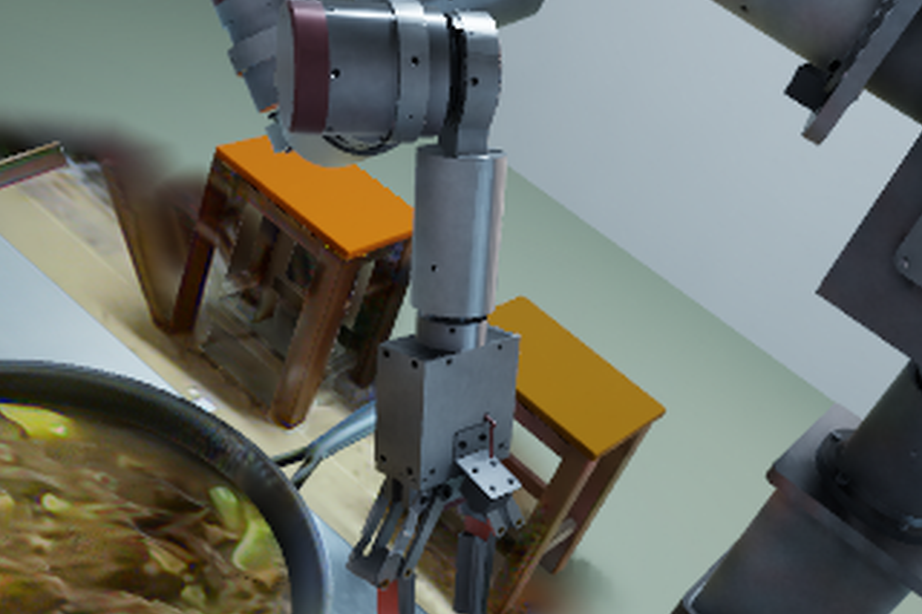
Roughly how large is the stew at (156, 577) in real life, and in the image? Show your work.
True span ≈ 6.7 cm
Edge pixels: (107, 547), (201, 605)
Apparent span = √((201 − 107)² + (605 − 547)²) = 110 px
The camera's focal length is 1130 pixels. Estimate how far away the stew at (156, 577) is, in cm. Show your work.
Distance from the camera = focal length × true span ÷ apparent span = 1130 × 6.7 ÷ 110 = 68.8 cm
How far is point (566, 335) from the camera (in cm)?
206.0
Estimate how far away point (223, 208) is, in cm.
212.4
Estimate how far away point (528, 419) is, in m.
1.92
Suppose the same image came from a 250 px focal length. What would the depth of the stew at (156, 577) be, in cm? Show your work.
Distance from the camera = focal length × true span ÷ apparent span = 250 × 6.7 ÷ 110 = 15.2 cm
